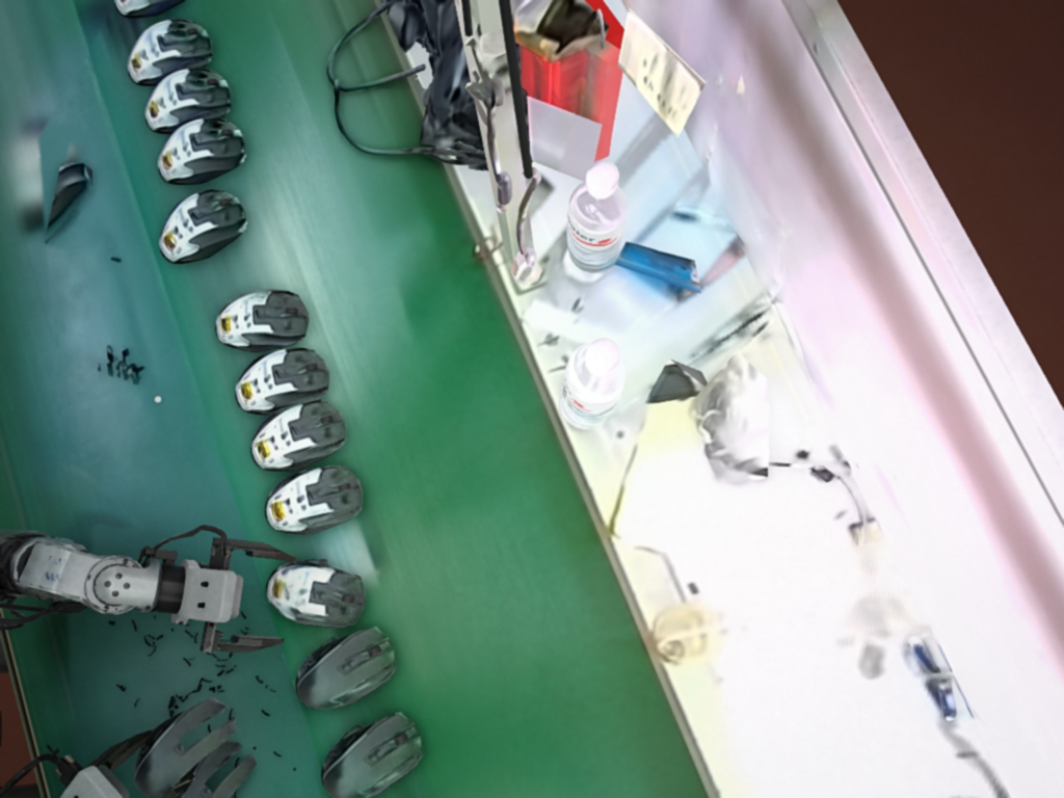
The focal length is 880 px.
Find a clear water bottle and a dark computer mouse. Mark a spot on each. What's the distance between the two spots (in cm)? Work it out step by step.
Clear water bottle: at (594, 227), depth: about 95.8 cm
Dark computer mouse: at (344, 671), depth: about 97.5 cm
Offset across the image: about 55.9 cm
Depth offset = 97.5 - 95.8 = 1.7 cm
Straight-line distance = sqrt(offset across the image^2 + depth offset^2) = sqrt(55.9^2 + 1.7^2) = 55.9 cm
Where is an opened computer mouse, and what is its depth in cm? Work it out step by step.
Location: (296, 584)
Edge pixels: (266, 585), (365, 598)
Size in the image = sqrt((365 - 266)^2 + (598 - 585)^2) = 100 px
Physical size: about 12.2 cm
Distance = focal length * physical size / size in the image = 880 * 12.2 / 100 = 107.4 cm
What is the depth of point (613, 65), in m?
0.946
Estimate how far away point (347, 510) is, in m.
1.031
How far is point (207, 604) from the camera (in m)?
0.857
